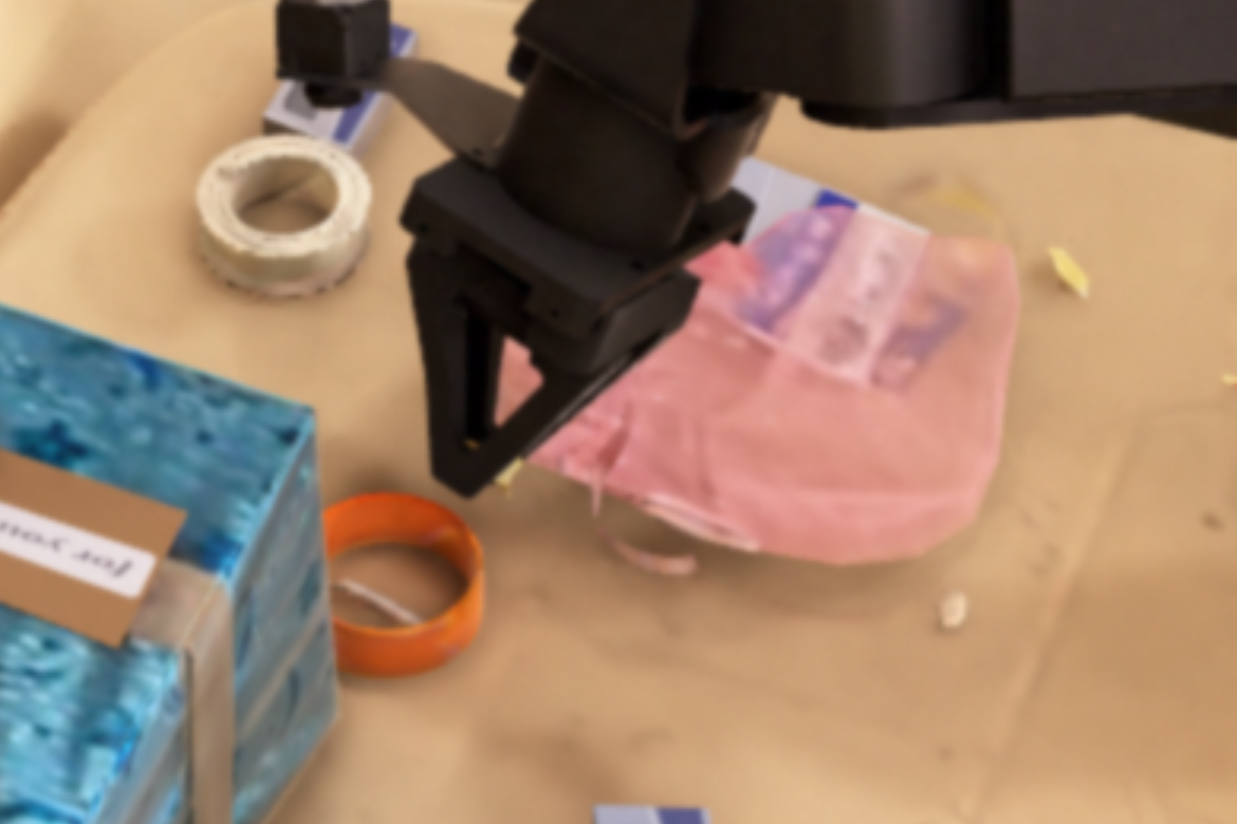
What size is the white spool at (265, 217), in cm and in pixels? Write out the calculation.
Physical size ≈ 5.2 cm
Edge pixels: (200, 217), (367, 217)
Size in pixels = 367 - 200 = 167 px
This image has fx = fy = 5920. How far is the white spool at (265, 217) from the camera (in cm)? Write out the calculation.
Depth = focal length · physical size / size in pixels = 5920 · 5.2 / 167 = 184.3 cm
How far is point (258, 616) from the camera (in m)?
1.622
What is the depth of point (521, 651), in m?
1.739
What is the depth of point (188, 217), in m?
1.868
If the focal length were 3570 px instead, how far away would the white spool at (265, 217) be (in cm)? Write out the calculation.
Depth = focal length · physical size / size in pixels = 3570 · 5.2 / 167 = 111.2 cm
